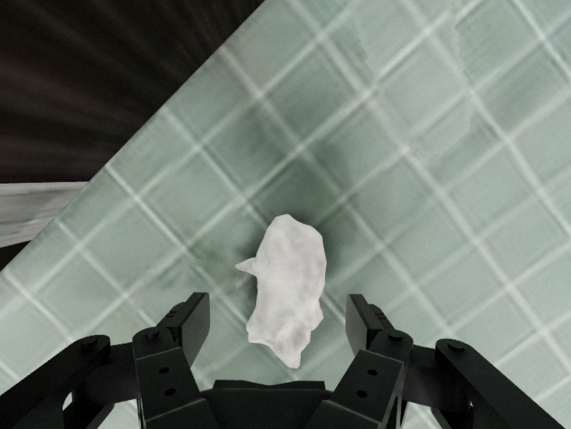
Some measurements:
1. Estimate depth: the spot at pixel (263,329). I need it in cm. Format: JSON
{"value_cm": 15.8}
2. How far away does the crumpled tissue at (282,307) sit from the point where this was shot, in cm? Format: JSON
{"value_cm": 15.6}
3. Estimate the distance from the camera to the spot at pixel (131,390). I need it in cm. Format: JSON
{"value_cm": 9.7}
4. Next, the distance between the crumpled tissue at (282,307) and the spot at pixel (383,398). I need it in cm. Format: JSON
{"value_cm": 9.3}
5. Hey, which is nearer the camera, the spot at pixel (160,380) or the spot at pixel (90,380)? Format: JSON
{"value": "spot at pixel (160,380)"}
